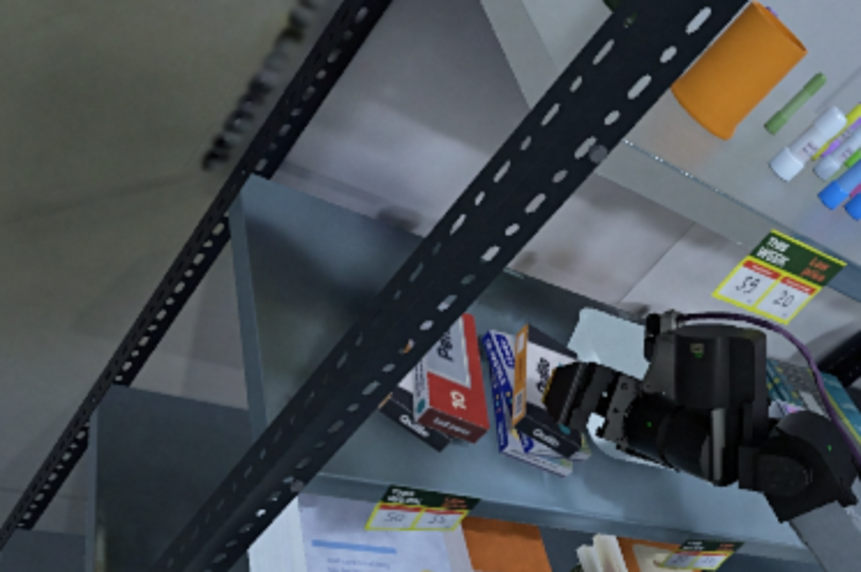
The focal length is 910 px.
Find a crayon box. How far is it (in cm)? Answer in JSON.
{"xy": [506, 434], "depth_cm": 93.3}
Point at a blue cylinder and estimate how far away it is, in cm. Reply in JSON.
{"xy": [850, 176], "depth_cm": 81.0}
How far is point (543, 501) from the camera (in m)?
0.925
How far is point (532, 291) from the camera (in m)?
1.201
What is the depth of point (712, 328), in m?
0.748
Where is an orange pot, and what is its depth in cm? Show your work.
Pixel: (732, 86)
Opposite edges: (693, 119), (784, 24)
Size in pixels = √((784 − 693)² + (119 − 24)²) = 132 px
Real size ≈ 11.1 cm
Depth = focal length × real size ÷ size in pixels = 910 × 11.1 ÷ 132 = 76.5 cm
